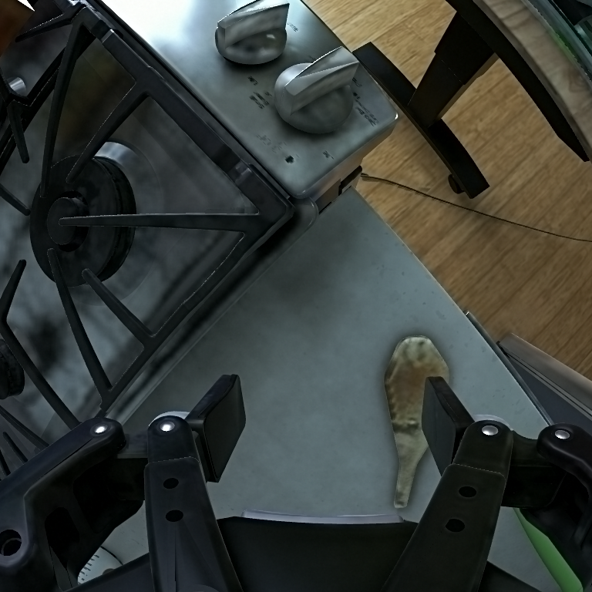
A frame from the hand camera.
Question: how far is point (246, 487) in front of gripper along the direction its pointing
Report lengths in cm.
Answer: Approximately 12.7 centimetres.

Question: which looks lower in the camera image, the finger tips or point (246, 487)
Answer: Point (246, 487).

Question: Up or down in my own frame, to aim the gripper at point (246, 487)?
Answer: Down.

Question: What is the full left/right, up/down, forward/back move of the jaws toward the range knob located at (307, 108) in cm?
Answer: Left: 1.9 centimetres, up: 14.4 centimetres, forward: 9.4 centimetres.

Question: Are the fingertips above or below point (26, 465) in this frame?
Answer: Above.

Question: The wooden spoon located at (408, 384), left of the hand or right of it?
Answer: Right.

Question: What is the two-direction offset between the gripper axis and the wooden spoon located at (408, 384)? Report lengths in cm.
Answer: Right: 5.4 centimetres, down: 4.9 centimetres.

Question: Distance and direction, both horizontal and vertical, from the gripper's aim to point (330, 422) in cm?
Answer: Left: 0.6 centimetres, down: 8.7 centimetres.

